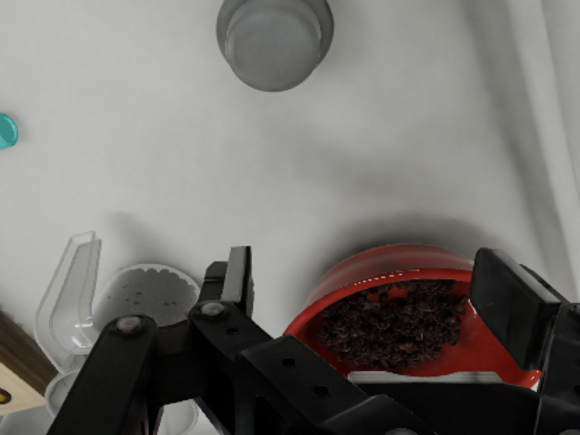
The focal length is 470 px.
How far does the camera sit from the grey small bottle at [269, 34]? (in meters) Answer: 0.150
What's the straight distance from point [323, 173] over to the grey small bottle at [269, 34]? (in meters) Answer: 0.123
For this image, is the camera closer to point [484, 430] or not, when compared with point [177, 375]? Return a boolean. Answer: True
Say the depth of point [63, 136]. (in meters) Answer: 0.251
Checking: how far is point [484, 430] from point [177, 375]? (in meters) Answer: 0.064
